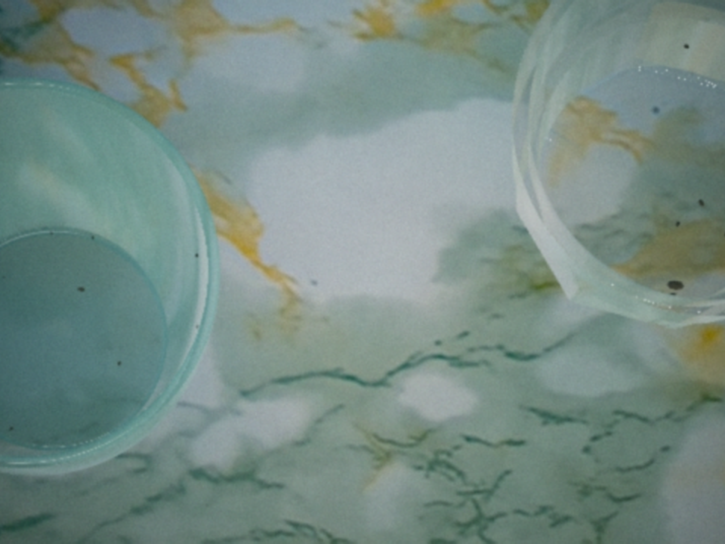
Query: What's the distance from my viewpoint to the teal glass at <30, 348>?
Result: It's about 71.2 centimeters away.
Query: Could you estimate how far pixel <414, 351> is from the camera?
Result: Depth: 72.1 centimeters.
Query: From this vantage point, how far off is pixel <502, 543>?
Result: I'd say 71.5 centimeters.
Query: Could you tell me how far apart pixel <450, 165> and the teal glass at <30, 348> really are?
Result: Roughly 11.0 centimeters.
